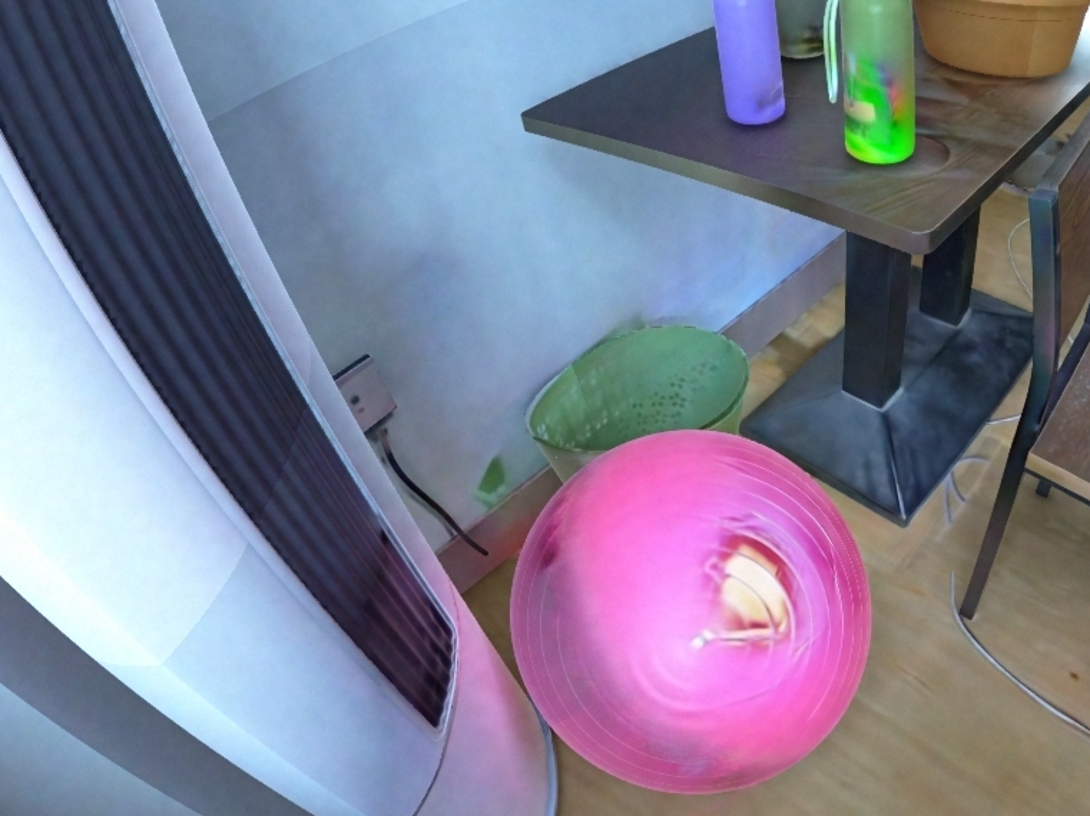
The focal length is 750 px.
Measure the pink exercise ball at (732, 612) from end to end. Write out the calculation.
Physical size ≈ 43.4 cm
Edge pixels: (510, 612), (870, 612)
Size in the image = 870 - 510 = 360 px
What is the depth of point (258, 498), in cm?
46.8
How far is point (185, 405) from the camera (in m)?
0.404
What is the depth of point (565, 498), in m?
0.918
